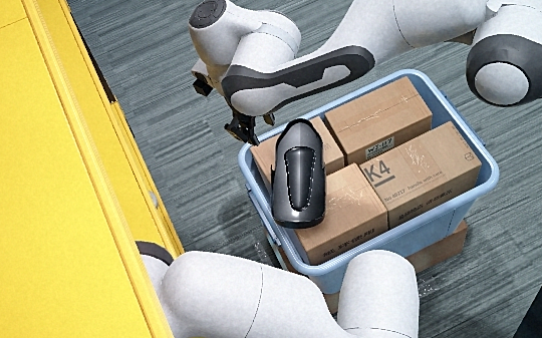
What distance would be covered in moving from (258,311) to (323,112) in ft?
3.81

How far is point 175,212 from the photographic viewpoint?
2423 millimetres

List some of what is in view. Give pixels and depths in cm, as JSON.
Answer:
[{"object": "black plastic housing", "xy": [292, 146], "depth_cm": 186.1}]

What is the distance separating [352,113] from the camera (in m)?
1.89

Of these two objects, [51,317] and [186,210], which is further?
[186,210]

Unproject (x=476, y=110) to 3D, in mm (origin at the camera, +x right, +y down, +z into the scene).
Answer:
(737, -209, 2480)

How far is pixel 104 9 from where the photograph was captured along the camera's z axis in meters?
2.99

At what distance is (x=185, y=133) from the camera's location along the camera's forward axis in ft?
8.50

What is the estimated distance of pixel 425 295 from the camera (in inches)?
84.68

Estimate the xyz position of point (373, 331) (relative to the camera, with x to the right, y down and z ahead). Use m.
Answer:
(0.132, 0.209, 0.885)

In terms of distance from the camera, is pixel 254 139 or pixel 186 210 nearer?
pixel 254 139

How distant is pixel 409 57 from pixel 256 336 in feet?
6.53

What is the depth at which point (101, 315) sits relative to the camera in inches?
25.88

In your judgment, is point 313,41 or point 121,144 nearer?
point 121,144

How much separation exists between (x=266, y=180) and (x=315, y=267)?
29.4cm

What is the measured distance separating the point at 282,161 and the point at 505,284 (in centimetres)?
84.6

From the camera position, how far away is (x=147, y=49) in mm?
2836

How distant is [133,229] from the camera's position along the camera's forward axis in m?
1.53
